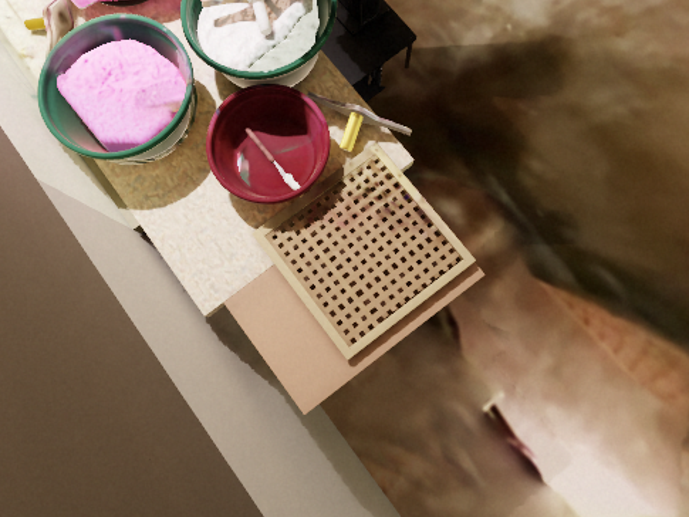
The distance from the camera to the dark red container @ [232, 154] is 1.119m.
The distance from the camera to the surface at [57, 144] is 1.037m.
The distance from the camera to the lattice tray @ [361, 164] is 1.095m.
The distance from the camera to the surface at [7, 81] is 1.032m.
